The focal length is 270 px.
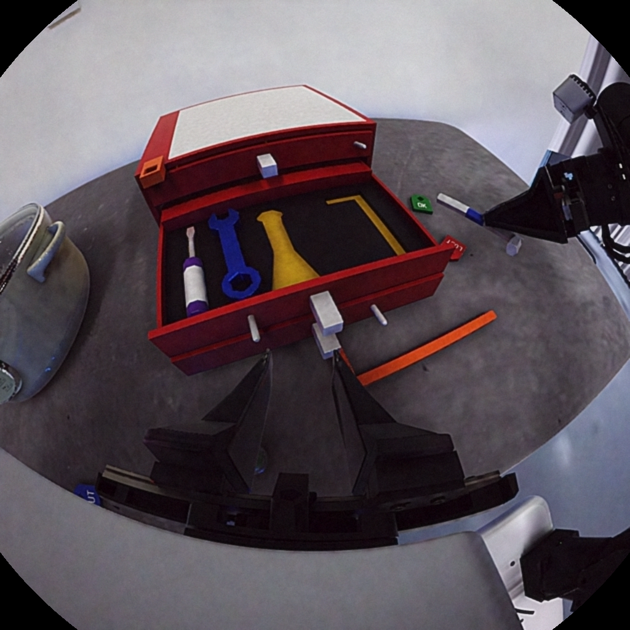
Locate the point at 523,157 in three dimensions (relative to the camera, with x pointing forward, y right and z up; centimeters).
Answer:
(74.9, 85.8, 64.6)

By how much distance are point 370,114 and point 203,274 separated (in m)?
0.669

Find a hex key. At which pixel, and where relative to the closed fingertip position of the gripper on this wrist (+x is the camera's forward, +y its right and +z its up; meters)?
(457, 207), offset (0.075, 0.147, 0.130)

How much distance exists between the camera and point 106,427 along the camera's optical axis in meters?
0.201

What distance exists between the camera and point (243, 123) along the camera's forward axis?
23.9 centimetres

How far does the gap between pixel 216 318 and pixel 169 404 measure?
0.401 ft

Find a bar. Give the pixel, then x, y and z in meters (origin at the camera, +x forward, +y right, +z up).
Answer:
(392, 365), at (0.228, 0.067, -0.044)

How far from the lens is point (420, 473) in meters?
0.070

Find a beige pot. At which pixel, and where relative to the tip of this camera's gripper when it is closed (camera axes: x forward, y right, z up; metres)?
[60,288], offset (0.053, -0.272, 0.053)

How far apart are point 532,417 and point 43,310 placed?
0.516 metres

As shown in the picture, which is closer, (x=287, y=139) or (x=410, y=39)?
(x=287, y=139)

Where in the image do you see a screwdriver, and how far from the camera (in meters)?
(194, 274), 0.196 meters

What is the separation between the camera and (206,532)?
0.050 m

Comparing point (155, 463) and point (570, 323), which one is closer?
point (155, 463)

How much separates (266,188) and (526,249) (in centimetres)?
38.9

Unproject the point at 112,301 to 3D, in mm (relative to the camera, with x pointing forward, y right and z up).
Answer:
(279, -257, 18)

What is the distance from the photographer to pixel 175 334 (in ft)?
0.524

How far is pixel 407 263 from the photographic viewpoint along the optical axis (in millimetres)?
188

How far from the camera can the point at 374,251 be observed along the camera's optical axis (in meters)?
0.219

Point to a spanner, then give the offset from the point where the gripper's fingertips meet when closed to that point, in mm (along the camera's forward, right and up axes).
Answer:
(239, 266), offset (47, -51, 61)

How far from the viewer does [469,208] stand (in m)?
0.221
